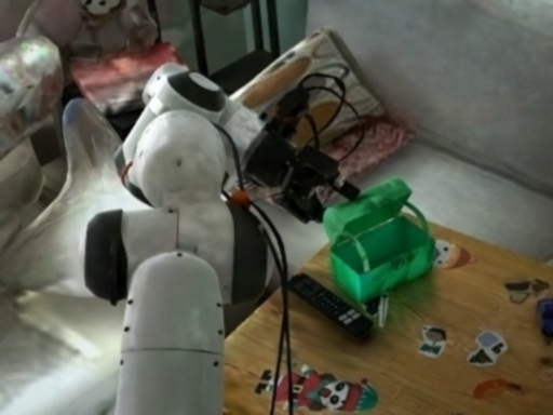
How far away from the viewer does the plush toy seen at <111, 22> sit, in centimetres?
318 cm
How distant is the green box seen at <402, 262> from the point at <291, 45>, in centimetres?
198 cm
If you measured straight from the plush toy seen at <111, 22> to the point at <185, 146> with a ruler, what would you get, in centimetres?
177 cm
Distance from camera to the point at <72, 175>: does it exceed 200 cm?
yes
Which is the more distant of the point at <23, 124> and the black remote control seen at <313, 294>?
the point at <23, 124>
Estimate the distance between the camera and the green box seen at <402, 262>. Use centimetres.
187 cm
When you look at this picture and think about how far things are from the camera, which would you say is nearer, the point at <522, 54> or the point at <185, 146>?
the point at <185, 146>
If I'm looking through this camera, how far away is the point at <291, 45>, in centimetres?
376 cm
